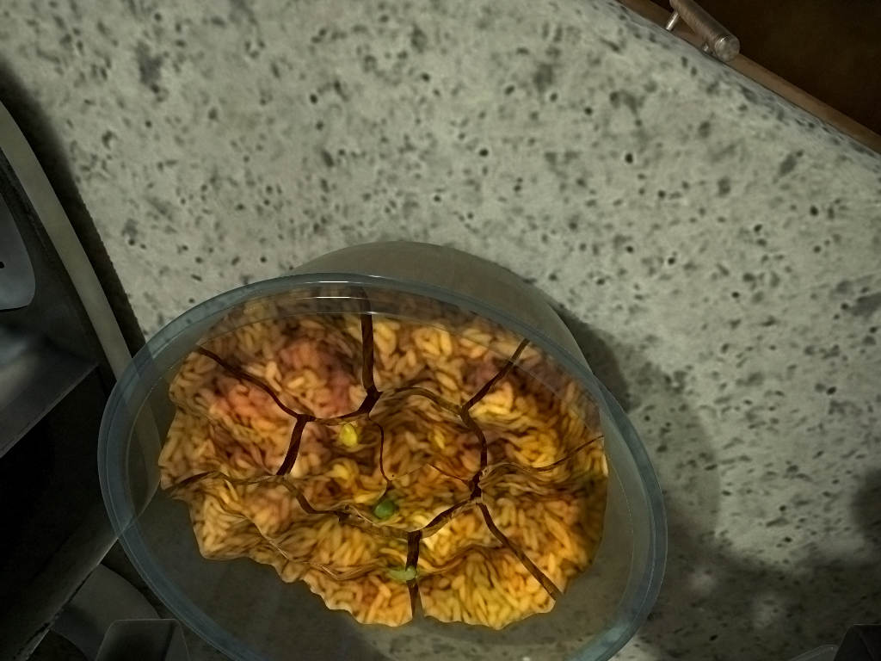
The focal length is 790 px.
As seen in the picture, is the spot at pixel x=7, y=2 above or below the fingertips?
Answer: above
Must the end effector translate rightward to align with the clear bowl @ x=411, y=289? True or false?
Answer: false
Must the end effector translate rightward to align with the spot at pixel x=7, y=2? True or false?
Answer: false
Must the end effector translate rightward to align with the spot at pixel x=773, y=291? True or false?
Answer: true
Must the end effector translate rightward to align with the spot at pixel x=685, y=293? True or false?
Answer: true
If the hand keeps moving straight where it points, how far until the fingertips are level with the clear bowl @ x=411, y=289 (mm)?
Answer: 91 millimetres
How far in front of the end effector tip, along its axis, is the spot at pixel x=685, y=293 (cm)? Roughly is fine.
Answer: 15 centimetres
